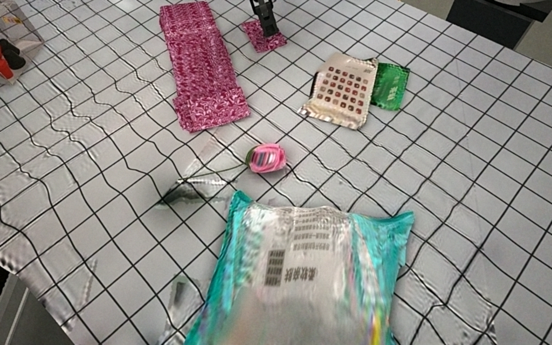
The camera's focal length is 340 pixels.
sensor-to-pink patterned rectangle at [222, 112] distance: 0.528 m
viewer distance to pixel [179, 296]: 0.398 m
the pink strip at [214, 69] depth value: 0.574 m
